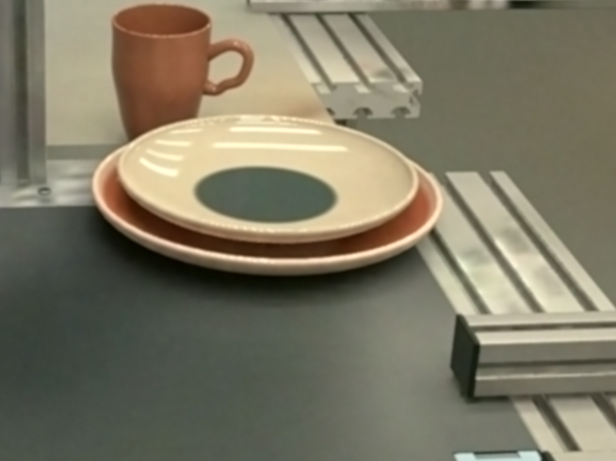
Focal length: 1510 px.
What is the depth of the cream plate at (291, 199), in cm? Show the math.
Real span ≈ 17.6 cm
Edge pixels: (117, 172), (418, 187)
Apparent span = √((418 - 117)² + (187 - 172)²) = 301 px
Depth = focal length × real span / apparent span = 1510 × 17.6 / 301 = 88.3 cm
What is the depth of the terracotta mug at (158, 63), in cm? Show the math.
Real span ≈ 8.1 cm
Edge pixels: (113, 80), (229, 38)
Apparent span = √((229 - 113)² + (80 - 38)²) = 123 px
Depth = focal length × real span / apparent span = 1510 × 8.1 / 123 = 99.4 cm
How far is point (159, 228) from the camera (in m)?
0.883
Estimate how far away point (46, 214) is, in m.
0.920
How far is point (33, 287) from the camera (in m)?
0.831
